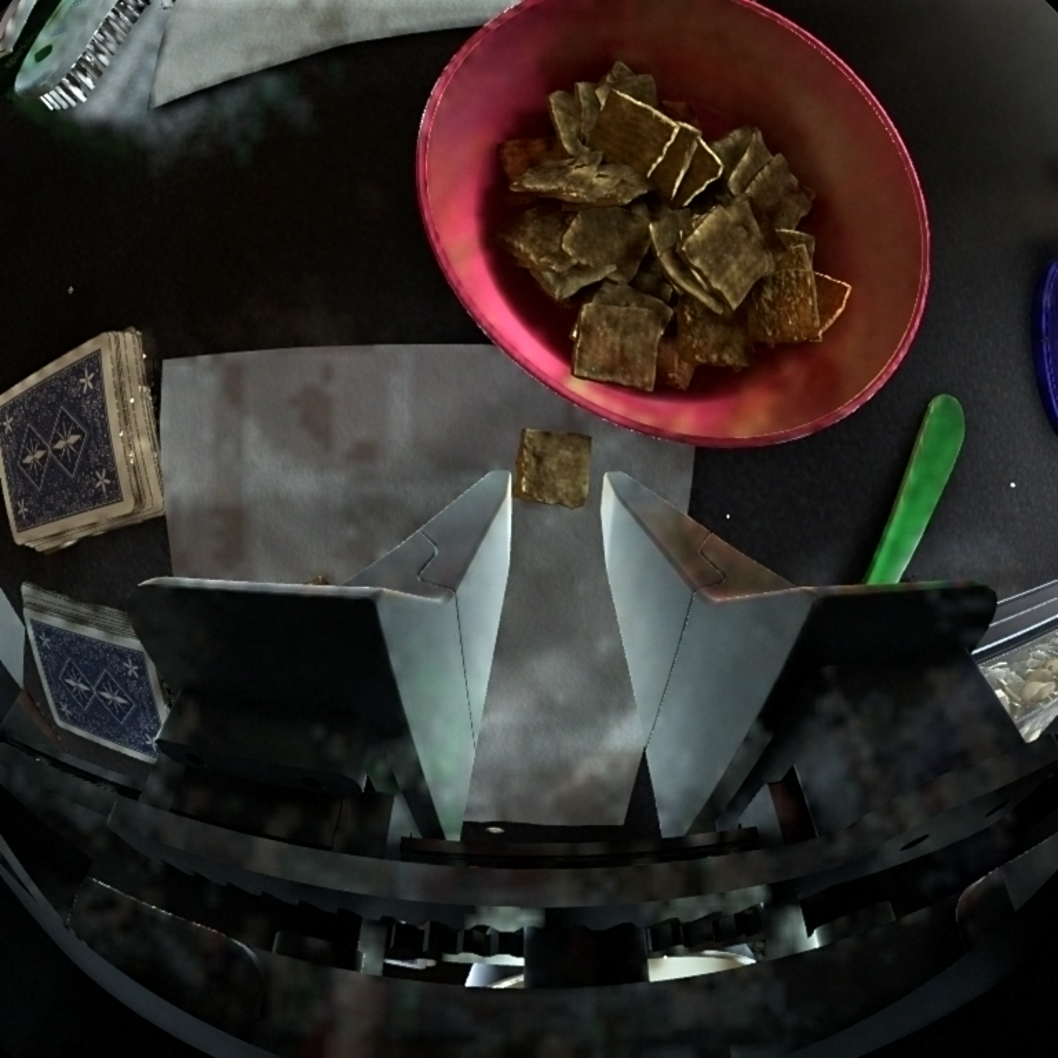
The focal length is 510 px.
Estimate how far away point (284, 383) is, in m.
0.132
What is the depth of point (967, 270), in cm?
12.2
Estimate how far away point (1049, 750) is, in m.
0.026
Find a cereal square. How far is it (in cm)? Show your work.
Location: (547, 458)
Endpoints: (550, 505), (555, 431)
Span in pixels = √((555 − 550)² + (505 − 431)²) = 74 px
Real span ≈ 2.0 cm
Depth = focal length × real span ÷ span in pixels = 510 × 2.0 ÷ 74 = 13.8 cm
